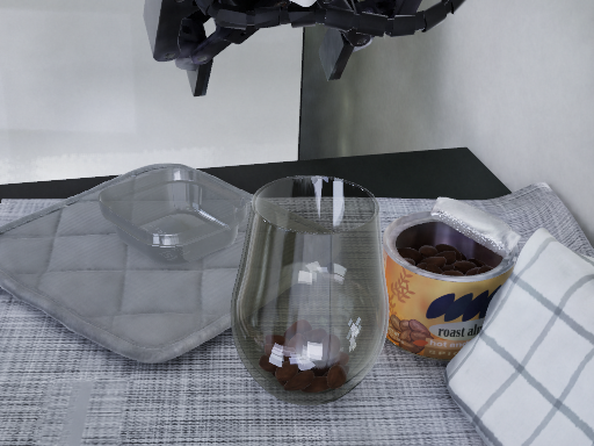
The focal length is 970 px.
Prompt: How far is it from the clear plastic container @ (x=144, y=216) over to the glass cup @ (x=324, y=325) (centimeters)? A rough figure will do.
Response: about 26 cm

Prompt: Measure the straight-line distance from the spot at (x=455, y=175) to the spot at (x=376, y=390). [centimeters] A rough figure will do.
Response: about 32 cm

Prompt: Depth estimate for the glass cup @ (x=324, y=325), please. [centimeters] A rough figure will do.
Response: about 52 cm

